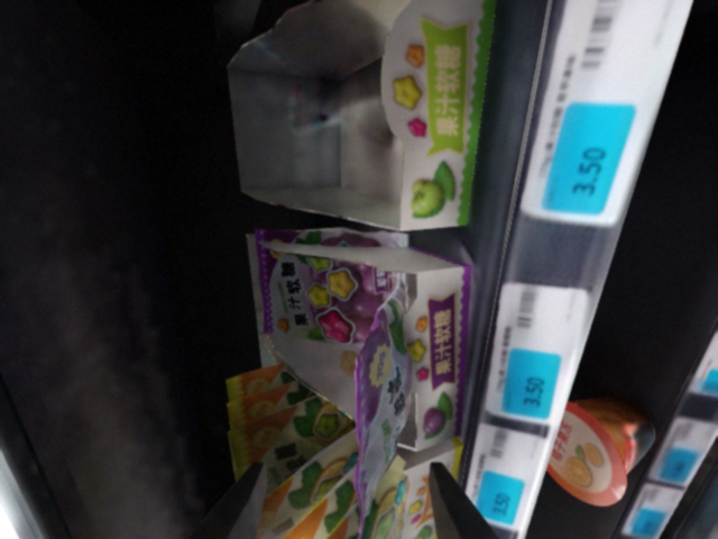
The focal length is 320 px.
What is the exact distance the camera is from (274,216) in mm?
436

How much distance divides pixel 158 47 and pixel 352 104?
0.739 feet

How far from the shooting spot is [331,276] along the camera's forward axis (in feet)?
0.77

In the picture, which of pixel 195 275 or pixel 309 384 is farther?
pixel 195 275

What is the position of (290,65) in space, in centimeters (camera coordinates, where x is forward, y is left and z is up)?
(25.5, 5.5, 16.2)

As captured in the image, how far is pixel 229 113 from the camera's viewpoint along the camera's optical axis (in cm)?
37.7

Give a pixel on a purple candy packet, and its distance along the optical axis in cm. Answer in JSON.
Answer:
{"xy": [385, 371], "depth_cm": 13.6}

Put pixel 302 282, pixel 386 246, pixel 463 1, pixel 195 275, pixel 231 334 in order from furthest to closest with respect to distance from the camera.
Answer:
pixel 231 334 > pixel 195 275 > pixel 302 282 > pixel 386 246 > pixel 463 1

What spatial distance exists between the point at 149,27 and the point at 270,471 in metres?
0.43

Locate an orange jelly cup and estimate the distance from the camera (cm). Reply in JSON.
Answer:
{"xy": [579, 467], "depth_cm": 28.8}

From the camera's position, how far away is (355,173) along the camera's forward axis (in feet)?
0.97

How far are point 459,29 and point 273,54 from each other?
14.8 centimetres

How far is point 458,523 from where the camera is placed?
0.09m

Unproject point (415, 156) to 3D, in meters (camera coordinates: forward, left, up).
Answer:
(0.145, -0.026, 0.051)

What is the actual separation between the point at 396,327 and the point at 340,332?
0.10m

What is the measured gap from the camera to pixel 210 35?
0.35m

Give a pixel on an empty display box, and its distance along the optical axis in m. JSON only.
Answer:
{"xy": [342, 108], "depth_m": 0.303}

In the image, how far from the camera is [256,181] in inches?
11.85

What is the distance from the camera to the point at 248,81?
0.27 m

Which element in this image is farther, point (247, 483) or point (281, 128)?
point (281, 128)
